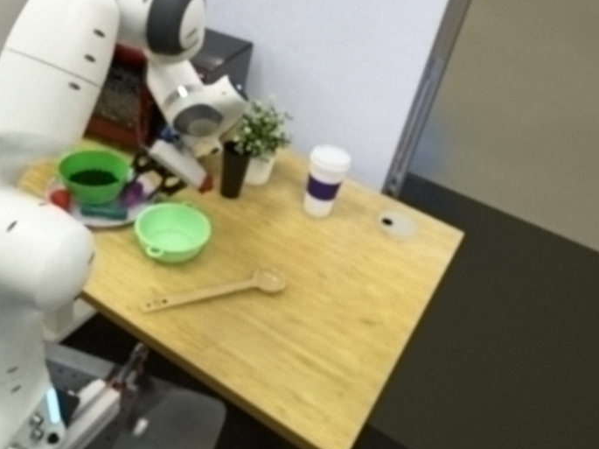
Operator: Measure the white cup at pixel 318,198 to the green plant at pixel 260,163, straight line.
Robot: 0.18 meters
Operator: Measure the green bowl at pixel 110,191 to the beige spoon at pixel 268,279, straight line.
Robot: 0.40 meters
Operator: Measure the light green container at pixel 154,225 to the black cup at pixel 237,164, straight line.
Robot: 0.25 meters
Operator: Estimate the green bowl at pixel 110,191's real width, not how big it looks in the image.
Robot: 0.16 meters
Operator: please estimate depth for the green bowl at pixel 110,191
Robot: 1.22 meters
